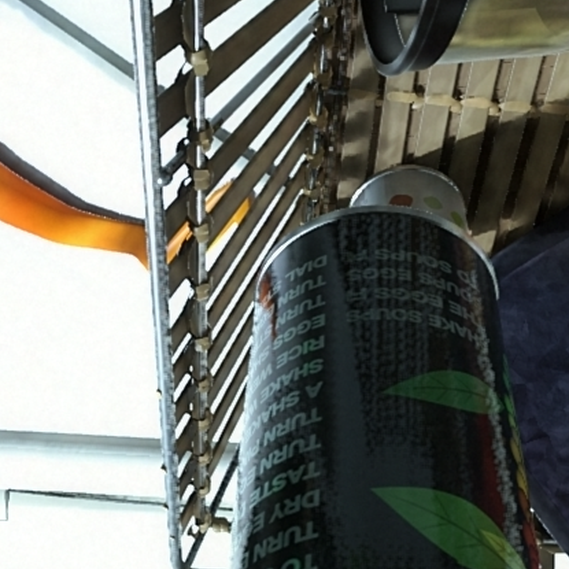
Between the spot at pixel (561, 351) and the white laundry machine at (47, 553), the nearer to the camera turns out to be the spot at pixel (561, 351).
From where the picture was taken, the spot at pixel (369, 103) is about 28 centimeters away.
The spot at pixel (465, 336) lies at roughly 12 centimeters from the camera.
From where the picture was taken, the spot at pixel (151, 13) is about 17 centimeters away.
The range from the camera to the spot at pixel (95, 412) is 40 centimeters.
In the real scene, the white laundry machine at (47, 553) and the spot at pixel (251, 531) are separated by 38 centimeters, point to point.
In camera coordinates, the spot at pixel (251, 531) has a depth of 11 centimeters.
